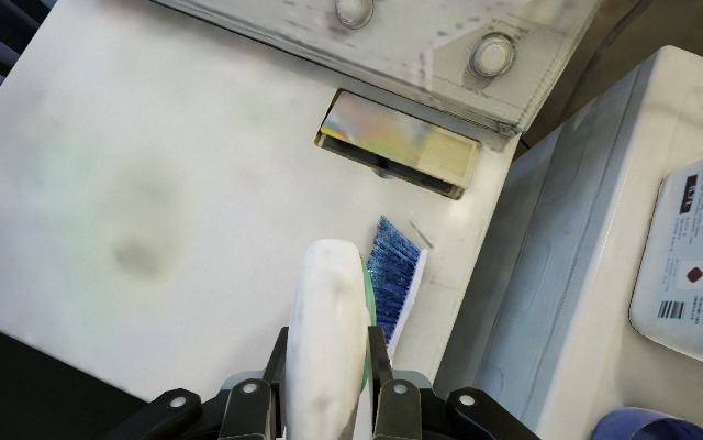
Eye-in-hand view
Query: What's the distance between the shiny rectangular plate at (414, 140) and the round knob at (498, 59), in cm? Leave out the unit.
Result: 14.0
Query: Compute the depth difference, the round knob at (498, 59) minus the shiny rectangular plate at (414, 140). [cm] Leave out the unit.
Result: -8.3
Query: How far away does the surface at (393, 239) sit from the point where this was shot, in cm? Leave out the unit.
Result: 47.4
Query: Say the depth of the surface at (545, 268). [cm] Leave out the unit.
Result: 49.9
